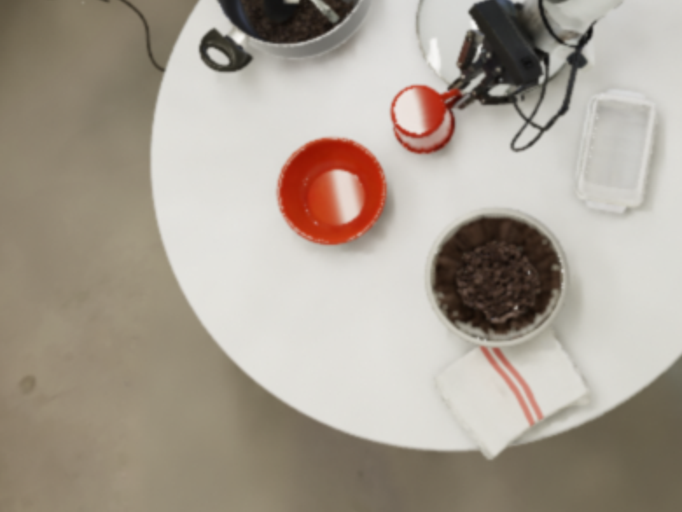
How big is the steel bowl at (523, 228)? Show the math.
Physical size ≈ 20.0 cm
Edges: (425, 277), (569, 277)
Apparent size = 569 − 425 = 144 px
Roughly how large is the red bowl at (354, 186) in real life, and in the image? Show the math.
Physical size ≈ 16.4 cm
Edges: (276, 190), (386, 190)
Apparent size = 386 − 276 = 110 px
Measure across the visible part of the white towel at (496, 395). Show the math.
Physical size ≈ 18.2 cm
Edges: (456, 418), (568, 355)
Apparent size = √((568 − 456)² + (418 − 355)²) = 129 px
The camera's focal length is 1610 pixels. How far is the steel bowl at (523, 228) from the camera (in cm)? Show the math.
Distance from the camera = focal length × physical size ÷ apparent size = 1610 × 20.0 ÷ 144 = 223.6 cm
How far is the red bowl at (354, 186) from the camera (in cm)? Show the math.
Distance from the camera = focal length × physical size ÷ apparent size = 1610 × 16.4 ÷ 110 = 240.0 cm
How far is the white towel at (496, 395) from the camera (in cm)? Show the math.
Distance from the camera = focal length × physical size ÷ apparent size = 1610 × 18.2 ÷ 129 = 227.1 cm
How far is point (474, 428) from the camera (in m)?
2.276
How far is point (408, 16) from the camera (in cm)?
247.2
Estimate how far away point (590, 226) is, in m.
2.327
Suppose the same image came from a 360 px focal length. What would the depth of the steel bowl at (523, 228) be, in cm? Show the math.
Distance from the camera = focal length × physical size ÷ apparent size = 360 × 20.0 ÷ 144 = 50.0 cm
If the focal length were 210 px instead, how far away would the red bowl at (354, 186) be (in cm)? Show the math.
Distance from the camera = focal length × physical size ÷ apparent size = 210 × 16.4 ÷ 110 = 31.3 cm
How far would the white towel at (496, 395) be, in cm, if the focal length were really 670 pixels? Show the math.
Distance from the camera = focal length × physical size ÷ apparent size = 670 × 18.2 ÷ 129 = 94.5 cm
